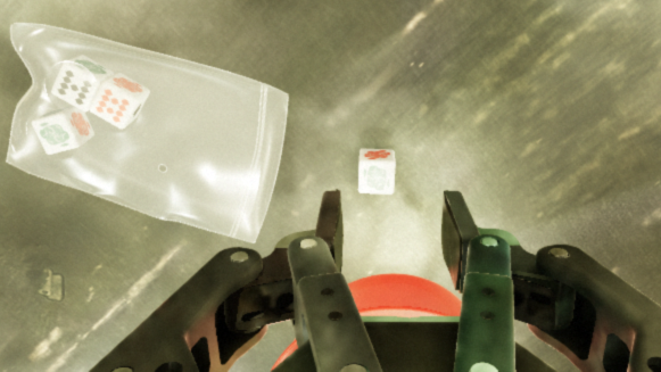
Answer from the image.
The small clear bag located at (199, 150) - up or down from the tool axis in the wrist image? up
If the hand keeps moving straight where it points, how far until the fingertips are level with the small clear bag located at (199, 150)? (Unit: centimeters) 3.8
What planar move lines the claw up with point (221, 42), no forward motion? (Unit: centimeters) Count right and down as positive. (-7.2, -5.4)
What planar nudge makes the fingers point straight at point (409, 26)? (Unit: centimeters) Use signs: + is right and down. (+0.9, -6.1)
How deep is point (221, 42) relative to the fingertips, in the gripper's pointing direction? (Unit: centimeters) 5.4
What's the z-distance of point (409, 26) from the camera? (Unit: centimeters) 22.9
